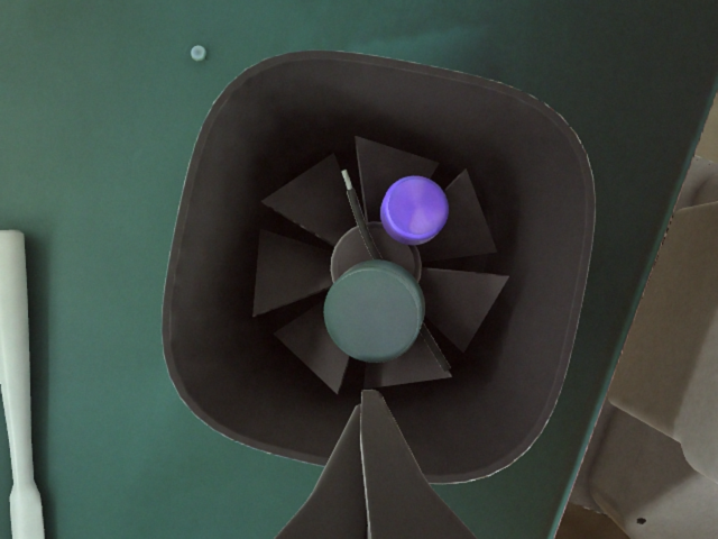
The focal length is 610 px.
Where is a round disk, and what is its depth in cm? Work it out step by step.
Pixel: (386, 308)
Edge pixels: (338, 347), (411, 275)
Apparent size = sqrt((411 - 338)^2 + (347 - 275)^2) = 103 px
Physical size ≈ 4.0 cm
Distance from the camera = focal length * physical size / apparent size = 610 * 4.0 / 103 = 23.7 cm
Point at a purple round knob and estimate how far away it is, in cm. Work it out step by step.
Pixel: (422, 206)
Edge pixels: (389, 234), (438, 185)
Apparent size = sqrt((438 - 389)^2 + (234 - 185)^2) = 69 px
Physical size ≈ 2.8 cm
Distance from the camera = focal length * physical size / apparent size = 610 * 2.8 / 69 = 24.8 cm
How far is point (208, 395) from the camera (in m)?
0.23
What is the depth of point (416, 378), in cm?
26.1
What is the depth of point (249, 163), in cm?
26.5
